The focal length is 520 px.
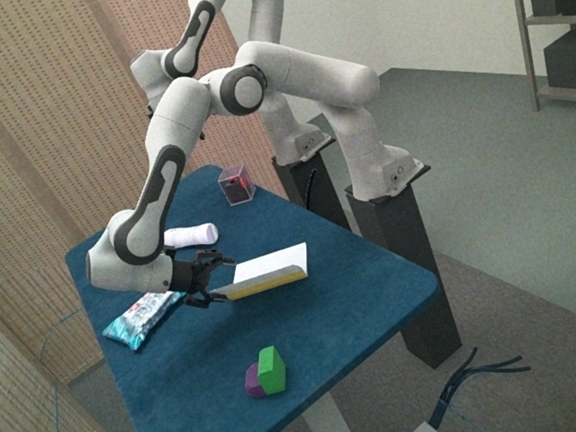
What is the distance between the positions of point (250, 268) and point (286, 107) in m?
0.664

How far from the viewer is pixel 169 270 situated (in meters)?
1.164

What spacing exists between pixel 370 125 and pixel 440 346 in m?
0.853

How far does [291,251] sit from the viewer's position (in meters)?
1.426

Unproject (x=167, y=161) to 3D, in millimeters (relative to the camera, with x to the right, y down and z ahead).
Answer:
(-251, -114, 1074)

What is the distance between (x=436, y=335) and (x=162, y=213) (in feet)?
3.632

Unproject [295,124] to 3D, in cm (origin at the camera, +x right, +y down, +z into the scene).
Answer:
(2.8, -32.9, 186.5)

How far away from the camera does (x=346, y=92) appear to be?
127.7 cm

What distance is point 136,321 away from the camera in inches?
54.19

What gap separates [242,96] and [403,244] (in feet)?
2.349

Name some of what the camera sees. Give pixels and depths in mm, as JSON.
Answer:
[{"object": "notebook", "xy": [253, 278], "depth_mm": 1209}, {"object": "white bottle", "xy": [209, 232], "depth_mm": 1624}, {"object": "purple toy brick", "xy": [252, 387], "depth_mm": 1036}, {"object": "clear box", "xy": [233, 180], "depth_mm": 1753}]

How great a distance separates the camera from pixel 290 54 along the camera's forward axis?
1.230 meters

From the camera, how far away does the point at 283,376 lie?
105.7 centimetres

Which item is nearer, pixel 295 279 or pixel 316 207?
pixel 295 279

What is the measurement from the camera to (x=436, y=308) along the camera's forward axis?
1.721 m

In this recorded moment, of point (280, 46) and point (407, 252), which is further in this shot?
point (407, 252)

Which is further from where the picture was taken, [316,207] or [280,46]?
[316,207]

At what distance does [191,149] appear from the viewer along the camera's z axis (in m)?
1.142
